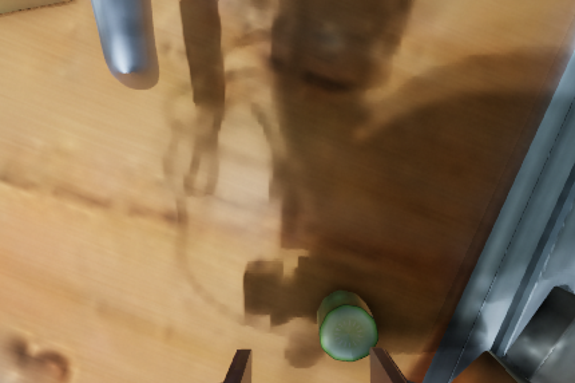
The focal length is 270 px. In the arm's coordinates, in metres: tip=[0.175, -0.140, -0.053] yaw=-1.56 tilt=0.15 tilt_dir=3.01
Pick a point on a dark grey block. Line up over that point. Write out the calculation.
Dark grey block: at (551, 330)
Going straight down, the gripper lands at: (307, 316)
Error right in the image ≈ 0.153 m
Error up in the image ≈ -0.001 m
Image right, in the arm's axes = (cos(yaw), sin(yaw)) = (cos(-1.56), sin(-1.56)) = (0.011, -1.000)
Image up, in the arm's axes = (-sin(yaw), cos(yaw)) = (1.000, 0.011)
Move = error right × image right + error up × image up = 0.153 × (0.011, -1.000) + (-0.001) × (1.000, 0.011) = (0.001, -0.153) m
New position = tip + move = (0.175, -0.140) + (0.001, -0.153) = (0.176, -0.293) m
Length of the move = √(0.001² + (-0.153)²) = 0.153 m
Lined up to begin with (within 0.02 m)? 0.153 ≥ 0.02, so no
